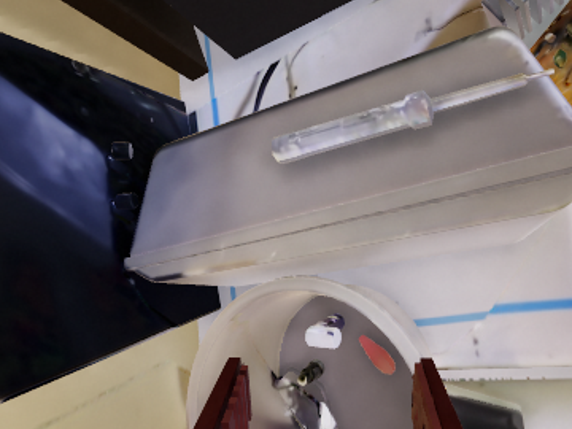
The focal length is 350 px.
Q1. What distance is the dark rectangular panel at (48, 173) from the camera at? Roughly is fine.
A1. 9 inches

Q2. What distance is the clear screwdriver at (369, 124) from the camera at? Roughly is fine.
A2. 6 inches

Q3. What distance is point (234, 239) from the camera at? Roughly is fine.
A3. 8 inches

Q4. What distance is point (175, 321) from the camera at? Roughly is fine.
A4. 11 inches

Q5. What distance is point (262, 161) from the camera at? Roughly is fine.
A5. 8 inches

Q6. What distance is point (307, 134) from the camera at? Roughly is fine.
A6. 7 inches

